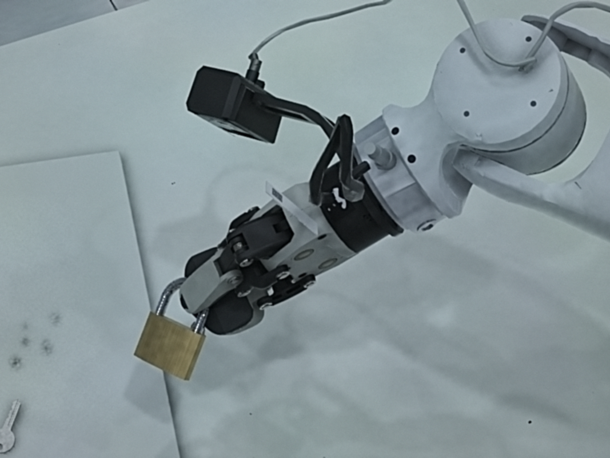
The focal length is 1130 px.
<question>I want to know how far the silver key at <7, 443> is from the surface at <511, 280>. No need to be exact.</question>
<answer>It comes to 42 cm.</answer>
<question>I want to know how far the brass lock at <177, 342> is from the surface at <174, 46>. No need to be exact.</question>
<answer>It comes to 40 cm.</answer>
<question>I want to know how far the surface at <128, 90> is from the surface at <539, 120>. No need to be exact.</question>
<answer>It comes to 50 cm.</answer>
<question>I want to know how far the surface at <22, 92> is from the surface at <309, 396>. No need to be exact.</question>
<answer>It comes to 39 cm.</answer>
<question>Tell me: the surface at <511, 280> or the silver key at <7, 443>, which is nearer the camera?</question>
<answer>That would be the silver key at <7, 443>.</answer>
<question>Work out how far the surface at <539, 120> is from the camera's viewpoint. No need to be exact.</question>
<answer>63 cm.</answer>
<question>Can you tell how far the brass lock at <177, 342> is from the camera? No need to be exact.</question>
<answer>Approximately 75 cm.</answer>
